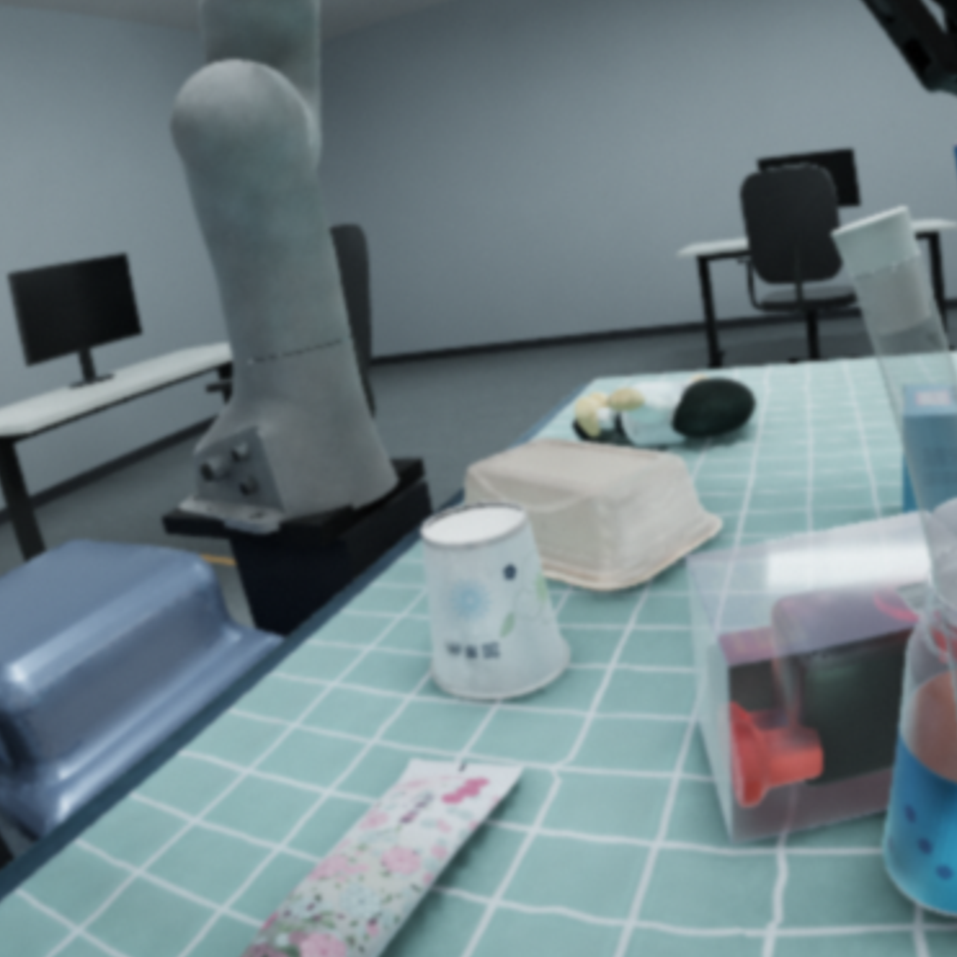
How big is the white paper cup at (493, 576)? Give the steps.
True size ~ 10.3 cm
Opposite edges: (488, 500), (503, 698)
Size in the image = sqrt((503 - 488)**2 + (698 - 500)**2) = 199 px
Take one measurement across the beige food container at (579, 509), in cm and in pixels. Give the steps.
True size ~ 17.5 cm
Opposite edges: (464, 495), (711, 527)
Size in the image = sqrt((711 - 464)**2 + (527 - 495)**2) = 249 px
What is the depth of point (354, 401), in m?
0.664
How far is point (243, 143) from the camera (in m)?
0.524
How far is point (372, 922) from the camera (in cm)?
20.0
